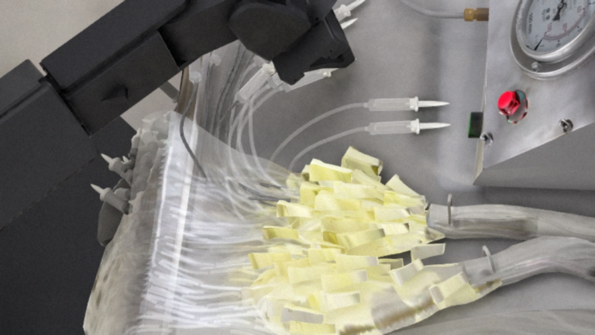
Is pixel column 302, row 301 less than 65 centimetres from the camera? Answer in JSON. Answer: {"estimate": false}
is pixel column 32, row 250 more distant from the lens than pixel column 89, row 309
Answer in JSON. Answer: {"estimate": true}
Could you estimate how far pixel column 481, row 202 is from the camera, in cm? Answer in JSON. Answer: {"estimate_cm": 134}
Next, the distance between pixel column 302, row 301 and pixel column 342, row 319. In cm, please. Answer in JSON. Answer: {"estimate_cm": 4}
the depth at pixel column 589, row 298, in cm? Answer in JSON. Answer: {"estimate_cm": 127}
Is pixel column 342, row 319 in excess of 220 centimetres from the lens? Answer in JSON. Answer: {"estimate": false}
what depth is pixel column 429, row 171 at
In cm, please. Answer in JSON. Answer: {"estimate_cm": 137}
